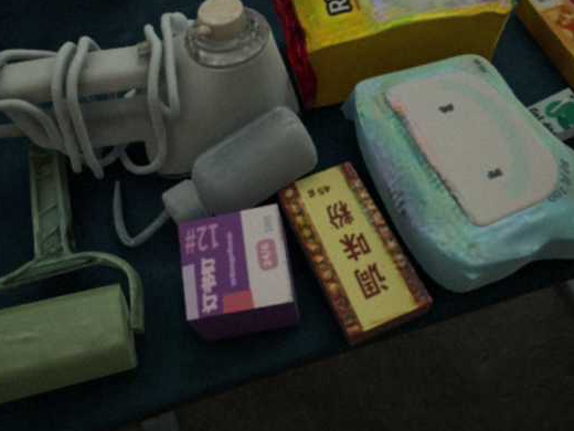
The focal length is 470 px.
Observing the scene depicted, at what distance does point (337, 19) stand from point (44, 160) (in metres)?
0.25

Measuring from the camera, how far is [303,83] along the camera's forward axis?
0.37m

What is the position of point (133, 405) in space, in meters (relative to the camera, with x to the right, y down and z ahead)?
(-0.098, 0.120, 0.299)

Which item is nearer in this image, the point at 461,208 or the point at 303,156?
the point at 461,208

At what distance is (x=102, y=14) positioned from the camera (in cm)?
50.1

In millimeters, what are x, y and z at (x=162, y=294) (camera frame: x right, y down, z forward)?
(-88, 56, 334)

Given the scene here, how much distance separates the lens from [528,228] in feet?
0.87

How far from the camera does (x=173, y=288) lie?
1.100ft

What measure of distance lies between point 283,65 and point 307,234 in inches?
5.15

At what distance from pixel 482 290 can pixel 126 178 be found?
0.29 meters

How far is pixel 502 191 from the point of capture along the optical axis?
27.4 centimetres

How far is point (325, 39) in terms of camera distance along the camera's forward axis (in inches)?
13.46

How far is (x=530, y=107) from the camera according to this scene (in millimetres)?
354

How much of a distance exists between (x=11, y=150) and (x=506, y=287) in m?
0.42

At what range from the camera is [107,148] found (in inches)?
16.05

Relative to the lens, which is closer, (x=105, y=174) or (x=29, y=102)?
(x=29, y=102)

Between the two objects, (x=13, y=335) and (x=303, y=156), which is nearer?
(x=13, y=335)
